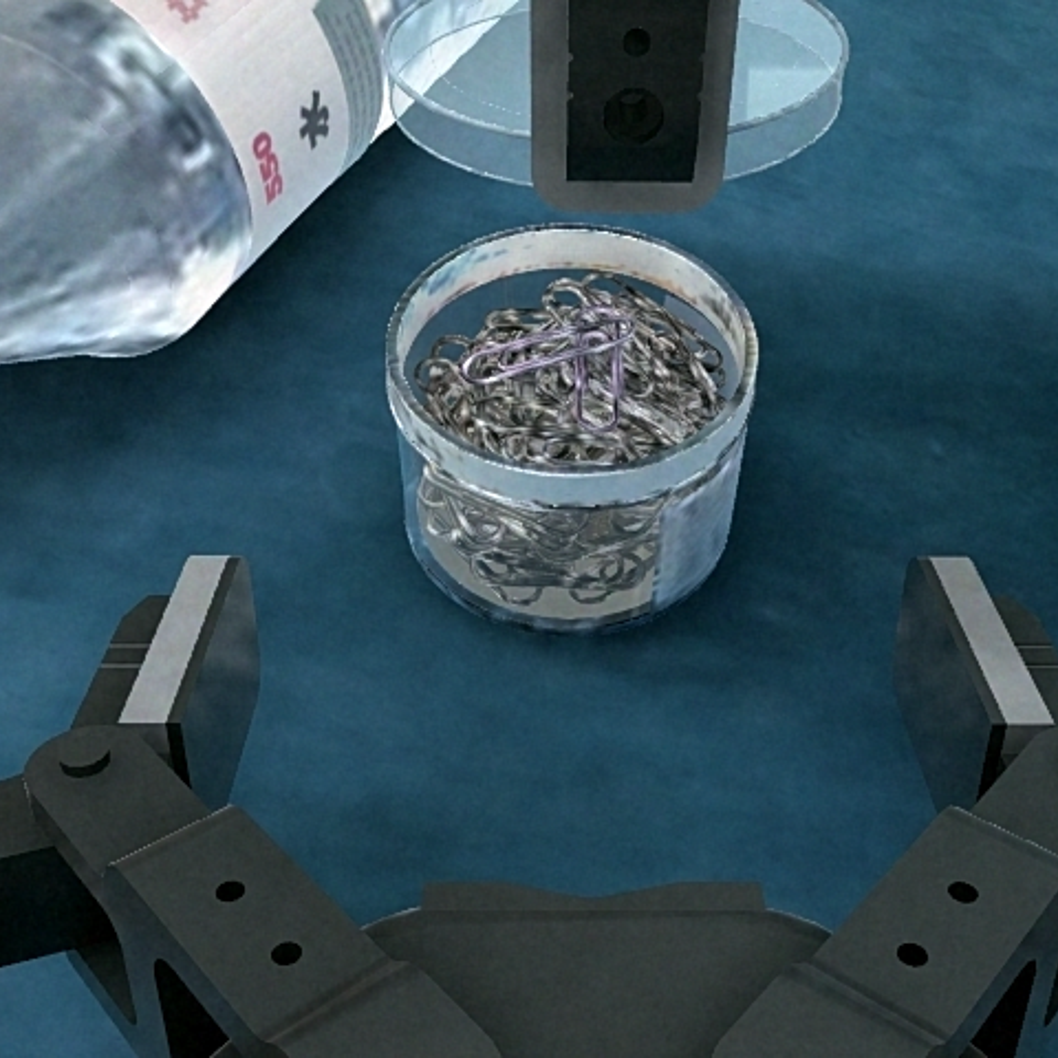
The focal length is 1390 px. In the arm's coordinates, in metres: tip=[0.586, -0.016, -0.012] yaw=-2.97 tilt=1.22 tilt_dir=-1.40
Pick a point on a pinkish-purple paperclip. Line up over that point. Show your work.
Pinkish-purple paperclip: pixel (616, 384)
Spot straight below the gripper: (570, 730)
Offset right in the image ~ 0.007 m
Offset up in the image ~ 0.040 m
Image right, in the arm's axes = (cos(yaw), sin(yaw)) = (cos(-2.97), sin(-2.97)) = (-0.985, -0.171)
Image up, in the arm's axes = (-sin(yaw), cos(yaw)) = (0.171, -0.985)
Move = offset right * image right + offset up * image up = 0.007 * (-0.985, -0.171) + 0.040 * (0.171, -0.985) = (0.000, -0.041) m
Goal = tip + move = (0.586, -0.016) + (0.000, -0.041) = (0.586, -0.057) m
Distance to move = sqrt(0.000**2 + (-0.041)**2) = 0.041 m
Lined up already (within 0.02 m)? 0.041 >= 0.02, so no
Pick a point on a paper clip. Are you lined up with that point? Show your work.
Paper clip: pixel (677, 338)
Spot straight below the gripper: (570, 730)
Offset right in the image ~ 0.017 m
Offset up in the image ~ 0.054 m
Image right, in the arm's axes = (cos(yaw), sin(yaw)) = (cos(-2.97), sin(-2.97)) = (-0.985, -0.171)
Image up, in the arm's axes = (-sin(yaw), cos(yaw)) = (0.171, -0.985)
Move = offset right * image right + offset up * image up = 0.017 * (-0.985, -0.171) + 0.054 * (0.171, -0.985) = (-0.008, -0.056) m
Goal = tip + move = (0.586, -0.016) + (-0.008, -0.056) = (0.578, -0.072) m
Distance to move = sqrt((-0.008)**2 + (-0.056)**2) = 0.057 m
Lined up (within 0.02 m)? 0.057 >= 0.02, so no
